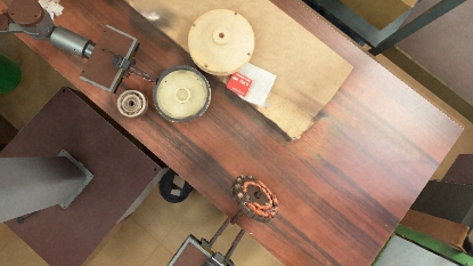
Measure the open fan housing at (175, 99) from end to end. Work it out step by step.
True size ~ 15.0 cm
Edge pixels: (161, 114), (201, 74)
Size in pixels = sqrt((201 - 161)**2 + (114 - 74)**2) = 57 px
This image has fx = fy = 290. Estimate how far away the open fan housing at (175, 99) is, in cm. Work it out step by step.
Depth = focal length * true size / size in pixels = 290 * 15.0 / 57 = 76.3 cm
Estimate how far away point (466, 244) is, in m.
1.165
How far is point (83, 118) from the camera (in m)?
1.272
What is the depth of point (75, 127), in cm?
126.5
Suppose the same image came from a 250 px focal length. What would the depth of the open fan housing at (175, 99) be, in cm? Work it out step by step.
Depth = focal length * true size / size in pixels = 250 * 15.0 / 57 = 65.8 cm
